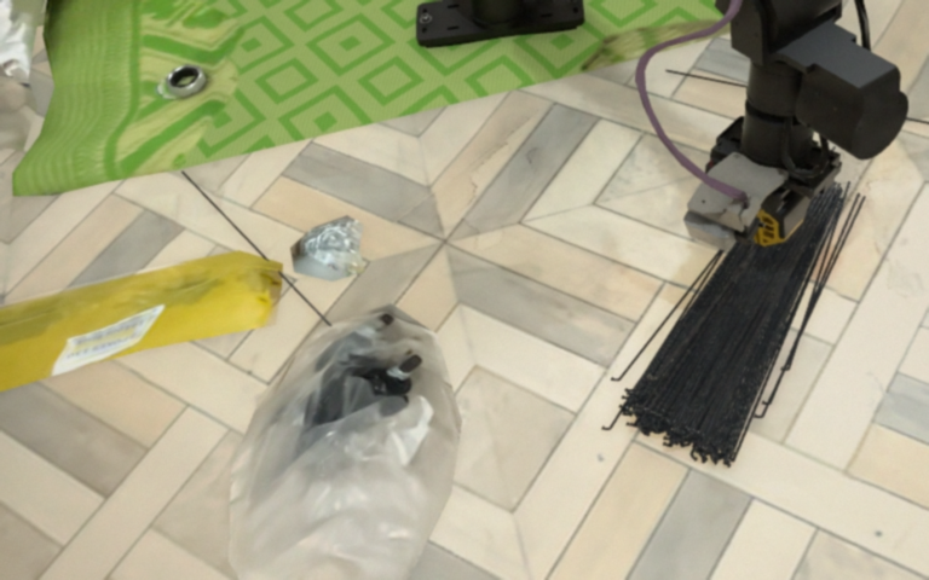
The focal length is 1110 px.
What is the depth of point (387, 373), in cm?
103.1
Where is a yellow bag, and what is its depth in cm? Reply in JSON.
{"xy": [59, 326], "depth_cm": 114.0}
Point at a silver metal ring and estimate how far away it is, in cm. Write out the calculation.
Position in the image: (182, 73)
Endpoints: (168, 87), (203, 73)
Apparent span = sqrt((203 - 168)^2 + (87 - 73)^2) = 38 px
Real span: about 4.5 cm
Depth = focal length * real span / apparent span = 1110 * 4.5 / 38 = 131.4 cm
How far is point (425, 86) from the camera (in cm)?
129.0
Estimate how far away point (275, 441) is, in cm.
100.4
